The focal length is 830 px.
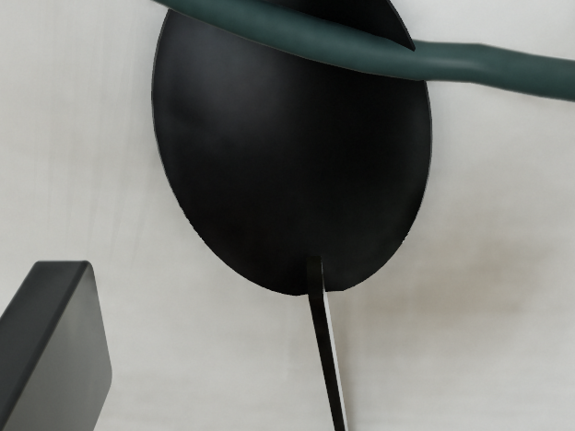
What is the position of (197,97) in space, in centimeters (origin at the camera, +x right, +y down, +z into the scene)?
(-2.1, -2.7, 19.3)

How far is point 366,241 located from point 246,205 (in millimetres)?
33

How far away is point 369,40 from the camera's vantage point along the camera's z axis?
0.179m

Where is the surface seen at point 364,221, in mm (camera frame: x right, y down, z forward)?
(20, 2, 218)

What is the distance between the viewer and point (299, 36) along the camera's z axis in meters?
0.176

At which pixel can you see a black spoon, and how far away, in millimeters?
[292, 155], 209 millimeters

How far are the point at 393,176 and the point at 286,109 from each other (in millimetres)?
32

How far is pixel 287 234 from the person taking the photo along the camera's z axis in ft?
0.729

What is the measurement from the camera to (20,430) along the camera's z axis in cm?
8.8

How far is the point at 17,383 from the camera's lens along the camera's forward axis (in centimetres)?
8.9

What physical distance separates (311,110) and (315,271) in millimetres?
45

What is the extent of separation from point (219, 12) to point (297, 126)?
4.1 centimetres

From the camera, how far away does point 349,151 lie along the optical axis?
0.207m

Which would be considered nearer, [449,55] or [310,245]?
[449,55]

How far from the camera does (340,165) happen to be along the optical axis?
0.689 feet

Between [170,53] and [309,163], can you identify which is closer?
[170,53]

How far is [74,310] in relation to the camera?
0.342ft

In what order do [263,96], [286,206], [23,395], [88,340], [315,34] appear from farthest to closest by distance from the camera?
1. [286,206]
2. [263,96]
3. [315,34]
4. [88,340]
5. [23,395]
